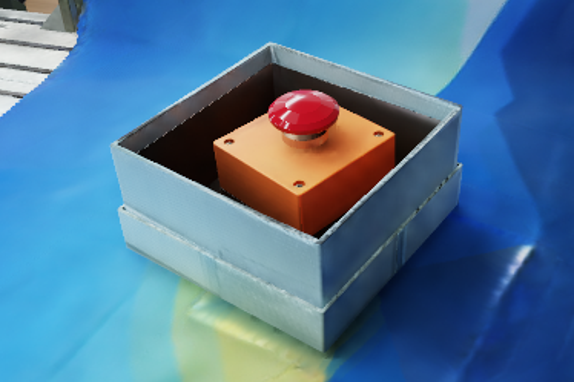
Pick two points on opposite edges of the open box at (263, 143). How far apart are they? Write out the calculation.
Real span ≈ 15.7 cm
Edges: (178, 100), (409, 216)
Span in the image = √((409 - 178)² + (216 - 100)²) = 258 px
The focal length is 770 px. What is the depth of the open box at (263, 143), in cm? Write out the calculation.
Distance = focal length · real span / span in the image = 770 · 15.7 / 258 = 46.9 cm
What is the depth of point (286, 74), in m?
0.52
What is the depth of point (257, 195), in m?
0.43
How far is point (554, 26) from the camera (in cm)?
59.0
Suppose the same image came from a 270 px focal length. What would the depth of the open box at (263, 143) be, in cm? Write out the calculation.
Distance = focal length · real span / span in the image = 270 · 15.7 / 258 = 16.4 cm
